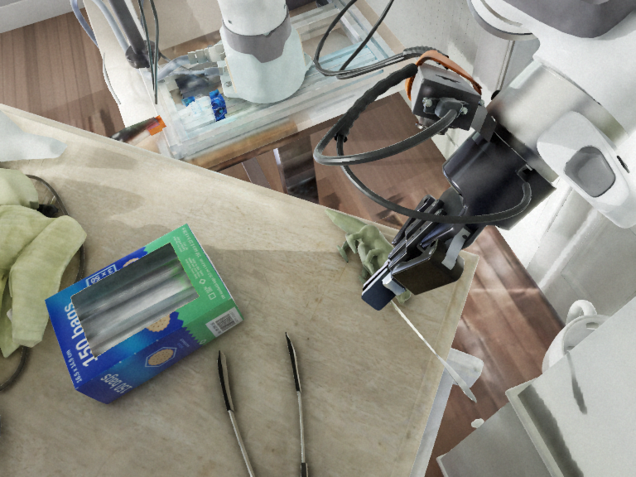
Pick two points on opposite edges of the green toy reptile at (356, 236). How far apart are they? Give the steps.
True span: about 5.7 cm
Edges: (338, 251), (371, 225)
Span in pixels = sqrt((371 - 338)^2 + (251 - 225)^2) = 42 px
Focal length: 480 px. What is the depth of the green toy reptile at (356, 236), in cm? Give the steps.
Distance = focal length * true span / span in pixels = 480 * 5.7 / 42 = 65.1 cm
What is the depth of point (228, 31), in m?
0.82
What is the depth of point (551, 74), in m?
0.32
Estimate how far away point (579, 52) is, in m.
0.31
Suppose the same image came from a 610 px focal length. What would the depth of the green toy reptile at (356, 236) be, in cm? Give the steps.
Distance = focal length * true span / span in pixels = 610 * 5.7 / 42 = 82.8 cm
